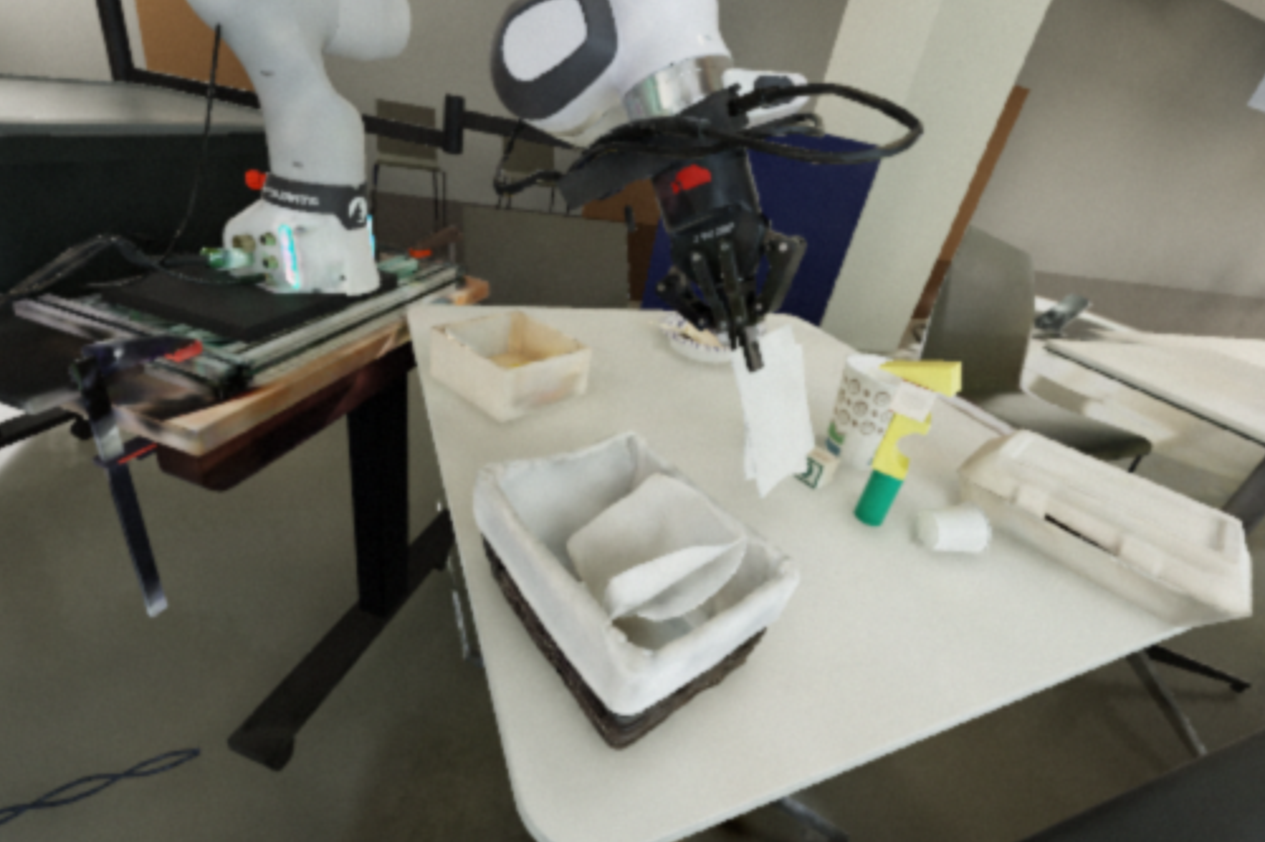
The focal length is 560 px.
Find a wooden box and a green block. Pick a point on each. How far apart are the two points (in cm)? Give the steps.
Wooden box: pixel (552, 367), depth ≈ 62.9 cm
Green block: pixel (884, 496), depth ≈ 53.4 cm
Offset across the image ≈ 34.9 cm
Depth offset = 62.9 - 53.4 = 9.5 cm
Total distance = sqrt(offset across the image^2 + depth offset^2) = sqrt(34.9^2 + 9.5^2) = 36.2 cm
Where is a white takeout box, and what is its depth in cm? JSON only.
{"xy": [1096, 532], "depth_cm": 50.4}
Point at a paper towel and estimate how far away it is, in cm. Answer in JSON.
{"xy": [626, 555], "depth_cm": 37.6}
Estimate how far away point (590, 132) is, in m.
0.487
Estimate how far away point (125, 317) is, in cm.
63.8
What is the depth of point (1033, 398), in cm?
177.9
